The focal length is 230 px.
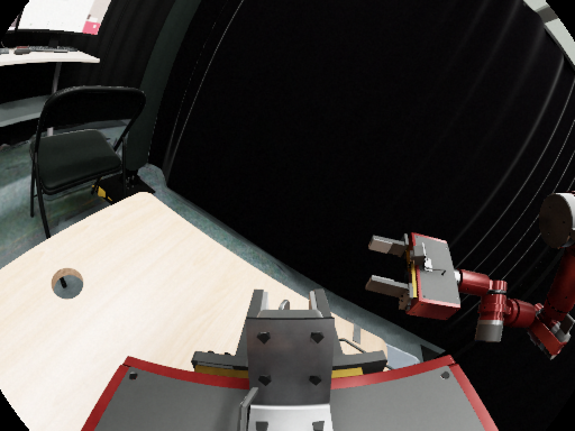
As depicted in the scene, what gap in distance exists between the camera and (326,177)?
102.4 cm

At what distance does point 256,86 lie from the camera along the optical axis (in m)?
0.920

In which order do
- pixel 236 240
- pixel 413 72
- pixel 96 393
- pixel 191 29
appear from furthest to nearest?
pixel 236 240 > pixel 191 29 > pixel 413 72 > pixel 96 393

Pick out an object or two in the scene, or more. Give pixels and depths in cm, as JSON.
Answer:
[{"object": "folding chair", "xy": [60, 153], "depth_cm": 59.0}]

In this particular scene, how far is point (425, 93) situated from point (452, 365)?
1.011 meters

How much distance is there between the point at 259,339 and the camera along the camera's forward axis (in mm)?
62

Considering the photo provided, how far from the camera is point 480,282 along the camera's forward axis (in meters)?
0.305

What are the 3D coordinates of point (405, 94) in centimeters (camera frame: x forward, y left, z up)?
(79.6, -50.0, 50.9)

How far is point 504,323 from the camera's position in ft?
0.934

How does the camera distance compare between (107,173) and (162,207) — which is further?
(107,173)

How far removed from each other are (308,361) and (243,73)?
1.072m

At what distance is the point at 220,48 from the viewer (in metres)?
0.825

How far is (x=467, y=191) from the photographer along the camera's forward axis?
888mm

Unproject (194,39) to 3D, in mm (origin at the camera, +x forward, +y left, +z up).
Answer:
(885, 477, 906)

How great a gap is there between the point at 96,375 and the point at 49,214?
1214mm

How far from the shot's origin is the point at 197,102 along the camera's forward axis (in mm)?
969

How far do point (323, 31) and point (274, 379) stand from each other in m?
1.067
